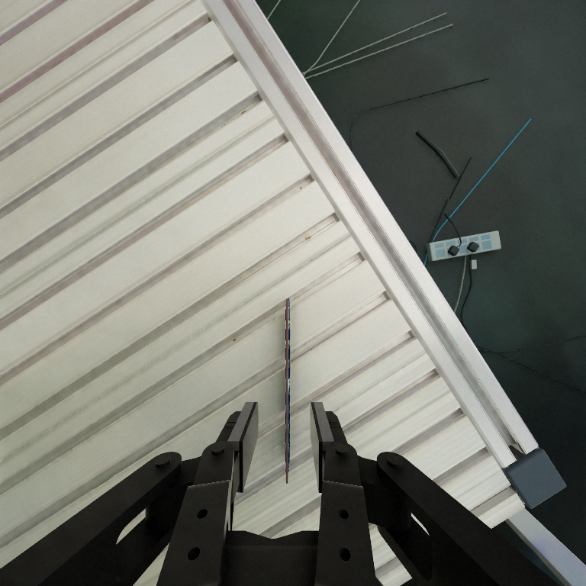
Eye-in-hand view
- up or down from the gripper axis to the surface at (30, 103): up
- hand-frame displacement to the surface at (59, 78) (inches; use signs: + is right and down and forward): (-8, -10, 3)
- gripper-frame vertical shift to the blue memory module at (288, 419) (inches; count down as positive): 1
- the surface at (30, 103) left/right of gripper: left
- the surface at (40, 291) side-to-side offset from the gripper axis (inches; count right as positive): -8
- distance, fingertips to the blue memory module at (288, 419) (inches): 2
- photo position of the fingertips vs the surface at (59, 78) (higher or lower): lower
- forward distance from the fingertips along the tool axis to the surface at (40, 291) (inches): 3
